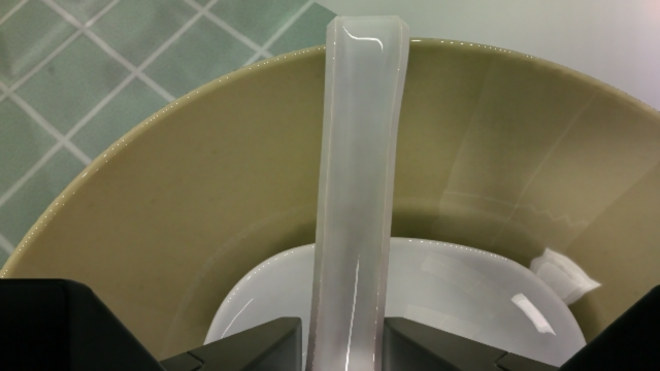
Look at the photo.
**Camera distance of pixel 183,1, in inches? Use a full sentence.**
Pixel 183,1 has a depth from the camera of 9.8 inches.

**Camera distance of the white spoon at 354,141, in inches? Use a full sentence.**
The white spoon at 354,141 has a depth from the camera of 3.5 inches.

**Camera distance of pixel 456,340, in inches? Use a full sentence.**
Pixel 456,340 has a depth from the camera of 2.7 inches.

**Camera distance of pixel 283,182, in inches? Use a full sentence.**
Pixel 283,182 has a depth from the camera of 6.3 inches.

